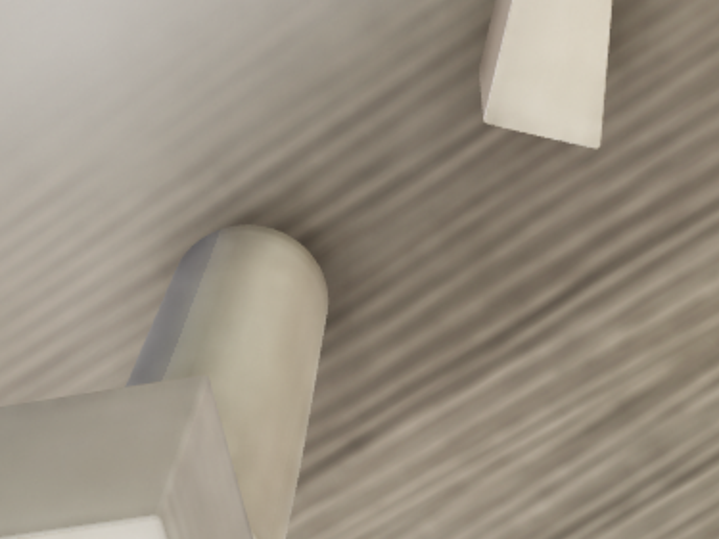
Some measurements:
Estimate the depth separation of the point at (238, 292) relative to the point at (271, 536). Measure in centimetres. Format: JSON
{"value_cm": 4.6}
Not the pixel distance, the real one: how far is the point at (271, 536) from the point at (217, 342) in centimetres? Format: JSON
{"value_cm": 3.9}
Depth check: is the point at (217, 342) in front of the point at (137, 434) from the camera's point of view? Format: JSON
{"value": false}
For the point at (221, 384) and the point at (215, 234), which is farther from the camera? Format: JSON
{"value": "point at (215, 234)"}
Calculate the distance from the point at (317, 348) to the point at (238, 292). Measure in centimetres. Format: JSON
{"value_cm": 1.8}
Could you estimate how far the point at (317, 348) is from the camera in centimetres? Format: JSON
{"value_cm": 24.0}
